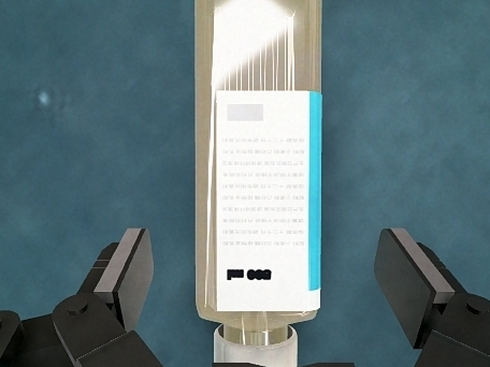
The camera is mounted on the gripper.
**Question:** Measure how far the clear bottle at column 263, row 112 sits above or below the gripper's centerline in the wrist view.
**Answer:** up 4.1 cm

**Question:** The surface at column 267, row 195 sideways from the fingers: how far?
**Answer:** right 0.3 cm

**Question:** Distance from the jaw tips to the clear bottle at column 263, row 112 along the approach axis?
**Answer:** 4.0 cm

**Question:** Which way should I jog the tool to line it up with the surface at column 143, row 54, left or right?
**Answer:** left

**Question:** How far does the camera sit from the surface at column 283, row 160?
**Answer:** 15.9 cm

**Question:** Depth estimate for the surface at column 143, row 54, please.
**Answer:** 21.3 cm

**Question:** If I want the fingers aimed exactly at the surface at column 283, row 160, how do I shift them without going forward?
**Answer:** right 1.0 cm; up 2.2 cm

